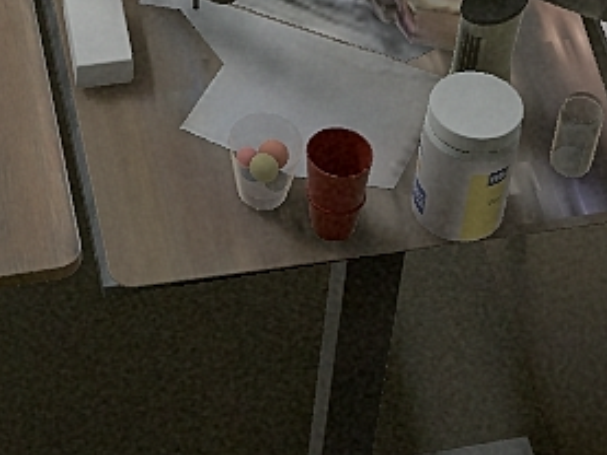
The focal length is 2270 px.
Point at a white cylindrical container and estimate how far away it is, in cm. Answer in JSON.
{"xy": [441, 197], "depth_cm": 275.9}
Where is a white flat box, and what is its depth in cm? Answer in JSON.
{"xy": [104, 55], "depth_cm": 289.8}
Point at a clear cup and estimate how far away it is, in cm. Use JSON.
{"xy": [264, 130], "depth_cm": 281.9}
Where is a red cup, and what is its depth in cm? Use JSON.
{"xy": [340, 184], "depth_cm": 271.2}
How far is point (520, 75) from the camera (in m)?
3.007
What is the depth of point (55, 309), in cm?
367.5
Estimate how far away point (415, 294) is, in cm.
376.3
